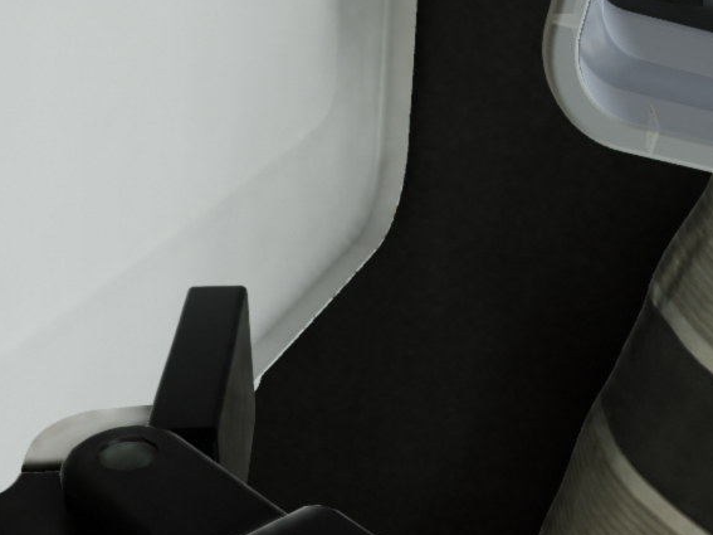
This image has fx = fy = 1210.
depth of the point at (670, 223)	65 cm
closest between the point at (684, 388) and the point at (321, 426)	the point at (684, 388)
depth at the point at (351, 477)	74 cm
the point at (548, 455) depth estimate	72 cm
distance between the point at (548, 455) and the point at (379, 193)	20 cm
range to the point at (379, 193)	64 cm
